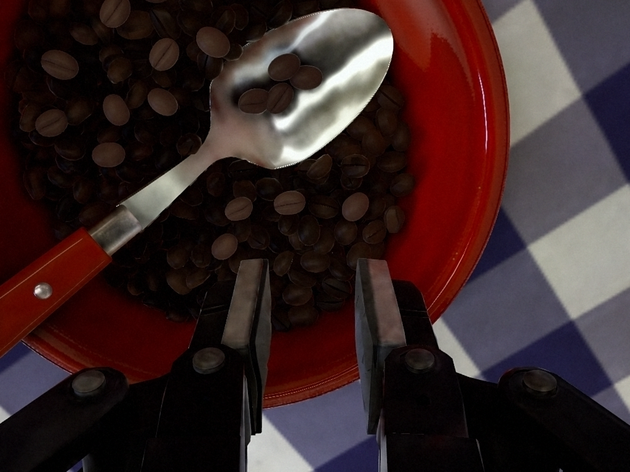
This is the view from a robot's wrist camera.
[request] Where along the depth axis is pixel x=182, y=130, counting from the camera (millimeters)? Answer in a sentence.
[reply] Seen from the camera, pixel x=182, y=130 lies at a depth of 193 mm.
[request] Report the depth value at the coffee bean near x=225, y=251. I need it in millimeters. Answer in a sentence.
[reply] The distance between the lens and the coffee bean near x=225, y=251 is 194 mm.
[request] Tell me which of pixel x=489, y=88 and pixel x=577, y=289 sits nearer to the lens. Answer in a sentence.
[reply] Of pixel x=489, y=88 and pixel x=577, y=289, nearest the camera position is pixel x=489, y=88.
